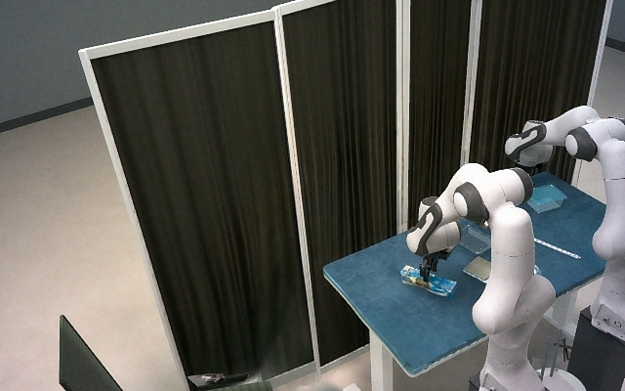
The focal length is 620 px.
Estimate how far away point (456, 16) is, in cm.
243.3
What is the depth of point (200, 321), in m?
2.415
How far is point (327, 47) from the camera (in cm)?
207.8
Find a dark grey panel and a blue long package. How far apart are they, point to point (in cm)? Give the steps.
Dark grey panel: at (72, 349), depth ≈ 199.4 cm
Blue long package: at (437, 288), depth ≈ 224.7 cm
Difference across the image ≈ 123.2 cm
Depth difference = 224.7 - 199.4 = 25.3 cm
Total distance = sqrt(difference across the image^2 + depth difference^2) = sqrt(123.2^2 + 25.3^2) = 125.8 cm
